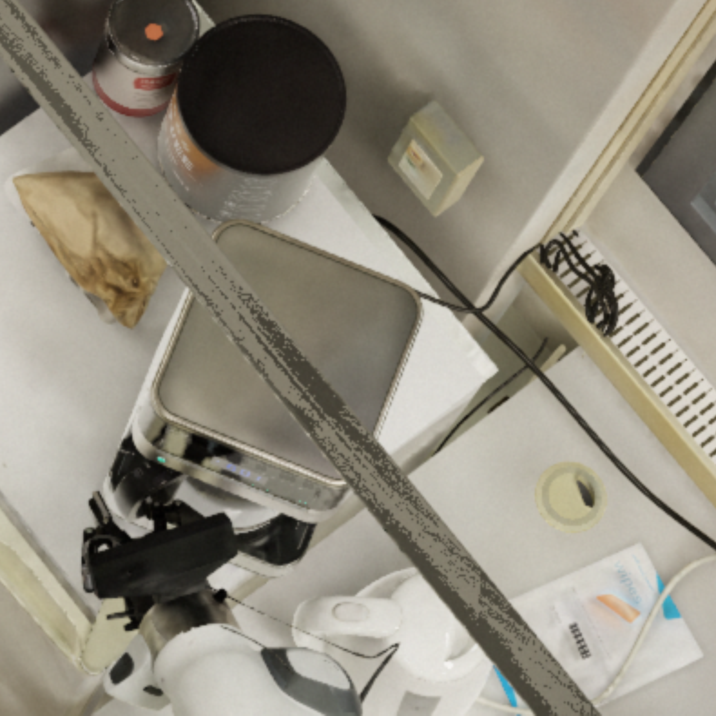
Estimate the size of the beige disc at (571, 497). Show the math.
Actual size ≈ 7.4 cm
Edges: (535, 497), (607, 497)
Size in the image = 607 - 535 = 72 px
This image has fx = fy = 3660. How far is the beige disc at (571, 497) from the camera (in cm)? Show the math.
Depth = focal length * actual size / size in the image = 3660 * 7.4 / 72 = 376.2 cm
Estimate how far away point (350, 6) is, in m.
3.498
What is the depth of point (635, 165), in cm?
345.1
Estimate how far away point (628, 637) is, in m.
3.653
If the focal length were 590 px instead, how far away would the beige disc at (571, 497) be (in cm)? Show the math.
Depth = focal length * actual size / size in the image = 590 * 7.4 / 72 = 60.6 cm
